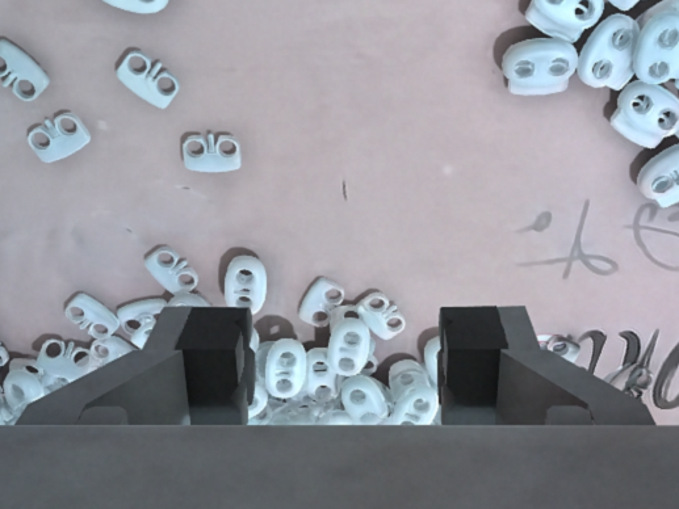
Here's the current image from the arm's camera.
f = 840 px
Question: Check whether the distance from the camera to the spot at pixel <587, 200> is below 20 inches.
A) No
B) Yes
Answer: B) Yes

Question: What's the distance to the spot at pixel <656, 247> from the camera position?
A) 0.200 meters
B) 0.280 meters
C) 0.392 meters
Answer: B) 0.280 meters

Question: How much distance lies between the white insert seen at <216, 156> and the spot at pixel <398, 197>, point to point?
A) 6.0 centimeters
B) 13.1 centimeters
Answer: A) 6.0 centimeters

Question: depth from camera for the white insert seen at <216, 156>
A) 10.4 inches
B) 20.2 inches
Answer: A) 10.4 inches

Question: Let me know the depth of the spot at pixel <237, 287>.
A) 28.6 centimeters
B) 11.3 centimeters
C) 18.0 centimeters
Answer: A) 28.6 centimeters

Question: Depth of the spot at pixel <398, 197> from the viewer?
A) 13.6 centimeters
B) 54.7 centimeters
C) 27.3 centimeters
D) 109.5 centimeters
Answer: C) 27.3 centimeters

